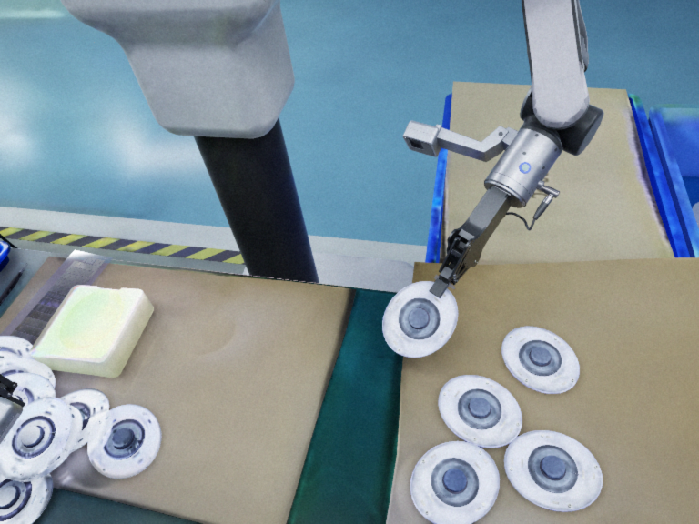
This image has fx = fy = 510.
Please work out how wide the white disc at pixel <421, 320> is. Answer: 8.5 centimeters
